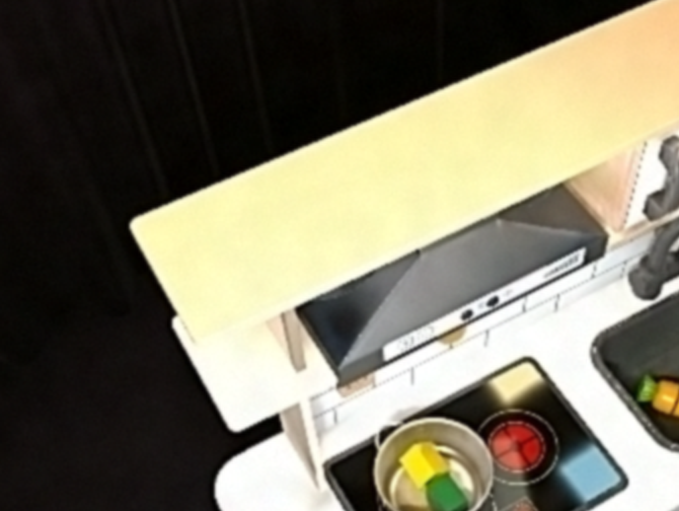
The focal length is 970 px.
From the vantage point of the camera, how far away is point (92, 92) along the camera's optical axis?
1561 mm

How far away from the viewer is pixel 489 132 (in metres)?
0.782

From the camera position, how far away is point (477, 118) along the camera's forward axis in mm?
793

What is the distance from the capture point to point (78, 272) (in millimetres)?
1789

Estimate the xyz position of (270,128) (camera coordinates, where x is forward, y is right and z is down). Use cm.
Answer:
(183.6, -12.2, -22.8)

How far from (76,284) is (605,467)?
1.126 m

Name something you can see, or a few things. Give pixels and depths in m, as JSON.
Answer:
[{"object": "silver metal pot", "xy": [402, 509], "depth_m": 1.004}, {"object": "tap spout", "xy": [659, 254], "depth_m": 1.092}]

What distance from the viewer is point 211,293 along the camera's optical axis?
703 mm

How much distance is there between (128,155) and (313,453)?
2.751 feet

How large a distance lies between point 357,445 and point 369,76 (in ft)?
3.210

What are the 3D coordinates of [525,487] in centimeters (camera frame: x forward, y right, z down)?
(100.9, 19.9, 24.7)

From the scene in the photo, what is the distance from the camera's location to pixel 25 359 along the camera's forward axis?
1.815m

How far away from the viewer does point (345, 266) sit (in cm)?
70.9

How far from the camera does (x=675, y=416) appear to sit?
3.661ft
